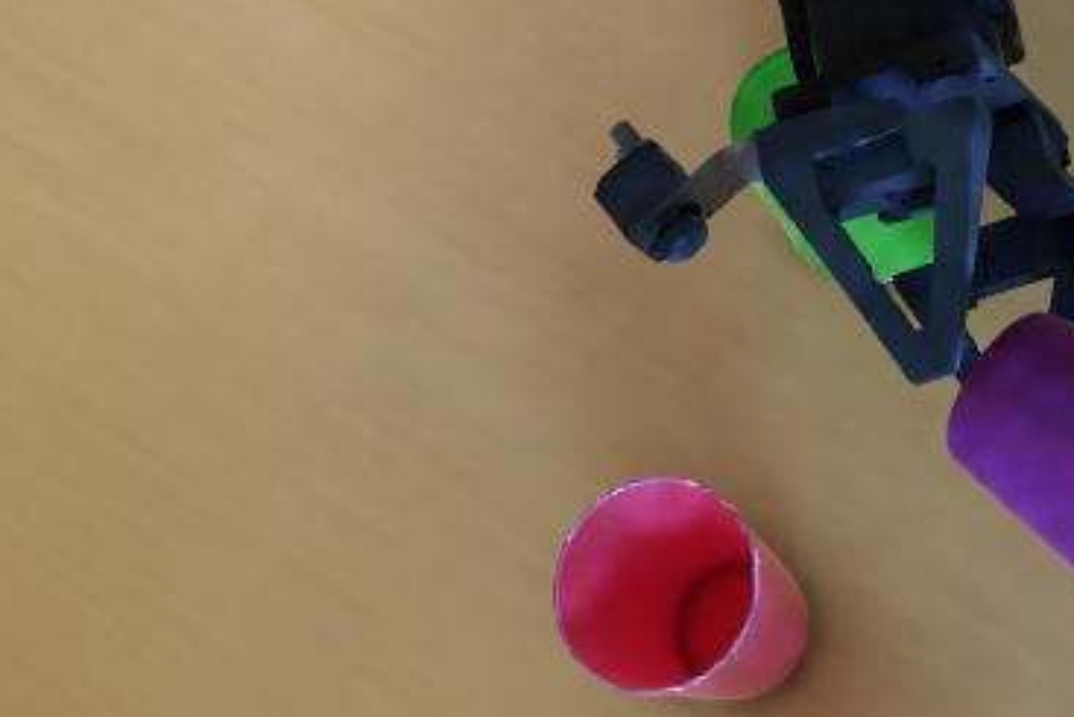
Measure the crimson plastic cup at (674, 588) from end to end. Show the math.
Actual size ≈ 8.9 cm
Endpoints: (553, 588), (798, 588)
Size in pixels = 798 - 553 = 245 px
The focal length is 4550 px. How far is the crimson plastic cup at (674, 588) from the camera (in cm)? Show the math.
Distance = focal length × actual size / size in pixels = 4550 × 8.9 / 245 = 165.3 cm
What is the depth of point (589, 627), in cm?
158.6
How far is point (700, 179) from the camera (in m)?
1.407
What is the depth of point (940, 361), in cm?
132.4
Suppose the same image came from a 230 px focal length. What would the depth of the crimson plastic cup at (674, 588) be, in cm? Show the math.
Distance = focal length × actual size / size in pixels = 230 × 8.9 / 245 = 8.4 cm
